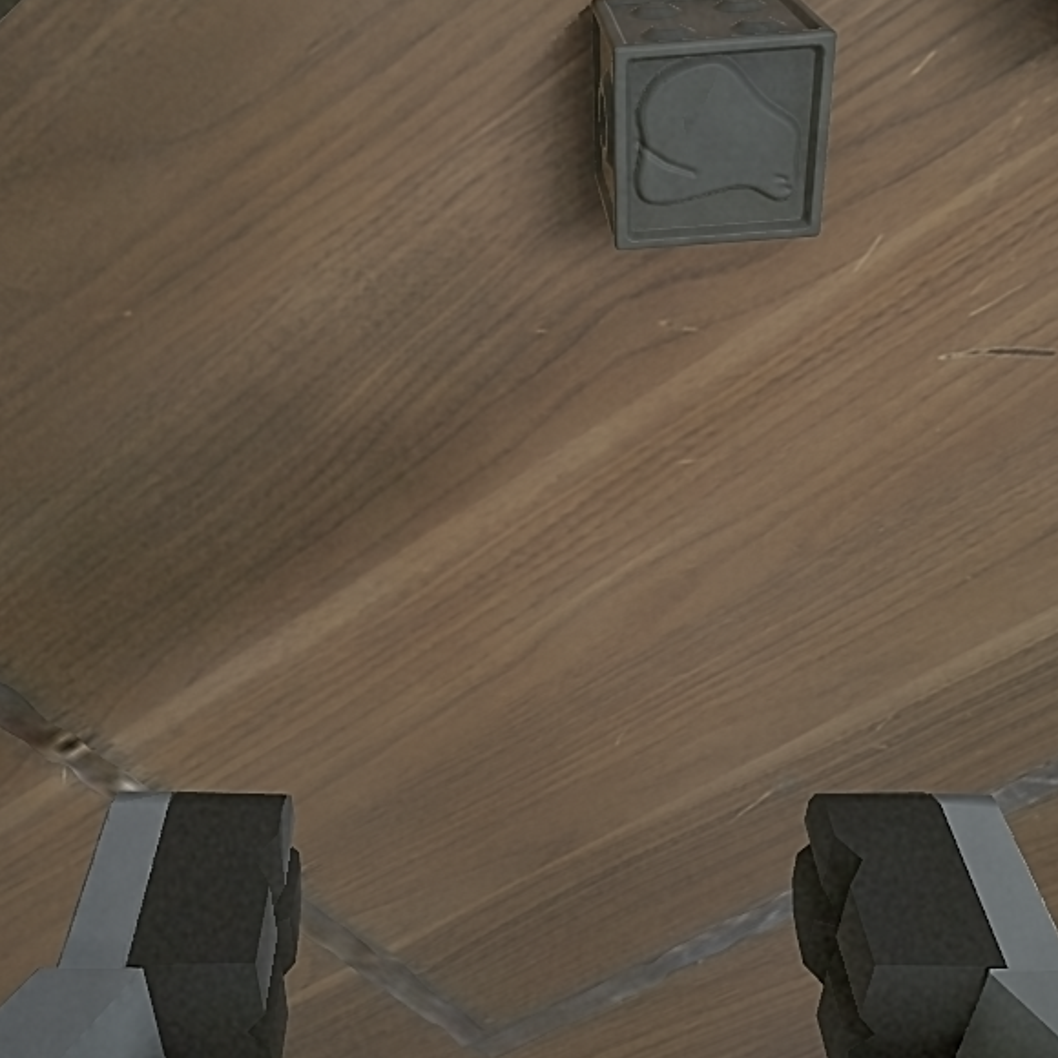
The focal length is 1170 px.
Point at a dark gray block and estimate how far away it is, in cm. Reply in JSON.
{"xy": [686, 145], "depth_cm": 29.2}
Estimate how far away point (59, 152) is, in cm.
34.6
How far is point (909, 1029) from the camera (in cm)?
8.9
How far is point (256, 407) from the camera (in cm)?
39.2
